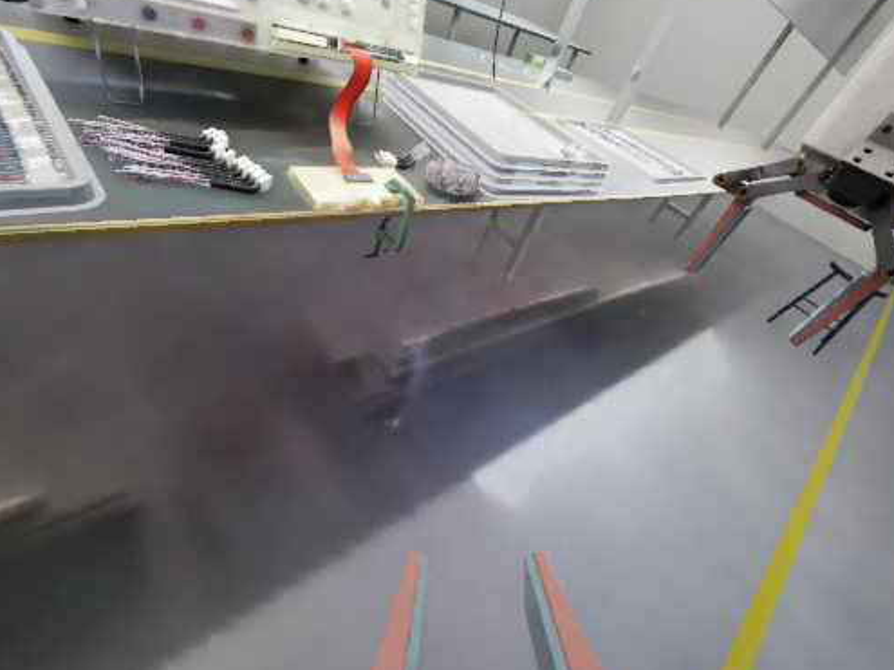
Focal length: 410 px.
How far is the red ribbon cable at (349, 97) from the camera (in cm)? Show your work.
True size ≈ 14.8 cm
Edges: (341, 173), (355, 48)
Apparent size = √((355 − 341)² + (173 − 48)²) = 126 px
Distance = focal length × true size / apparent size = 410 × 14.8 / 126 = 48.2 cm
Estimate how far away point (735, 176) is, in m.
0.295
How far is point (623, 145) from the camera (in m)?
1.197
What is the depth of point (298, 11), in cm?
48.8
